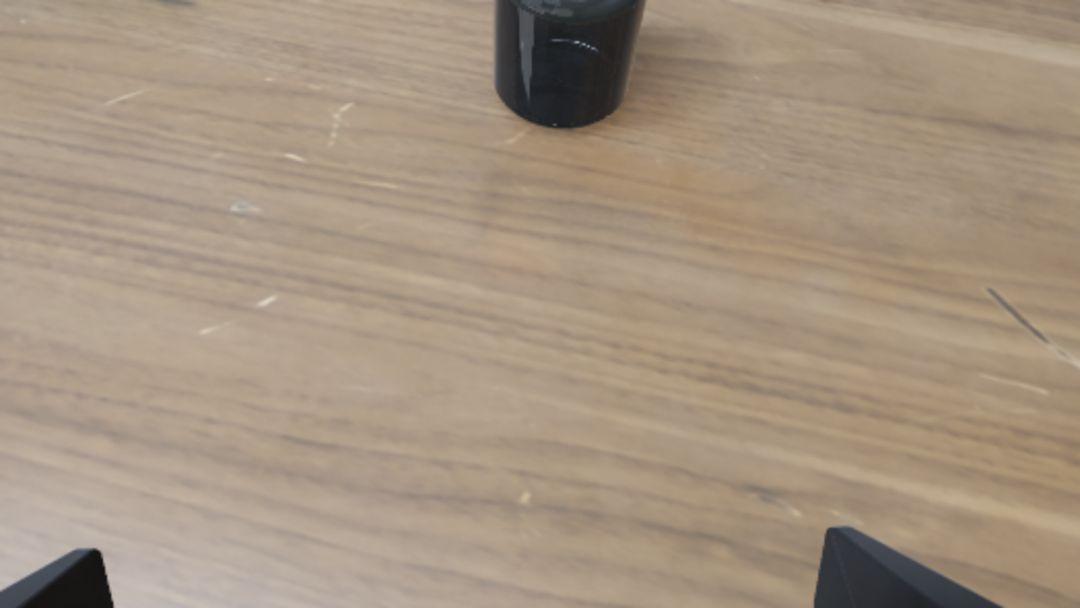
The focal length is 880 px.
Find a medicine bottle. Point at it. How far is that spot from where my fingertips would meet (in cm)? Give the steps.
Where the fingertips would meet: at (470, 576), depth: about 11.0 cm
Medicine bottle: at (578, 73), depth: about 26.4 cm
Ahead = object depth - fingertip depth = 26.4 - 11.0 = 15.4 cm
Right of the fingertips: about 2.6 cm
Down from the fingertips: about -10.0 cm
Straight-line distance = sqrt(ahead^2 + right^2 + down^2) = sqrt(15.4^2 + 2.6^2 + (-10.0)^2) = 18.5 cm
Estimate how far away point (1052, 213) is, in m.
0.278
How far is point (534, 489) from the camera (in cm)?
22.8
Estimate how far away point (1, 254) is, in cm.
26.1
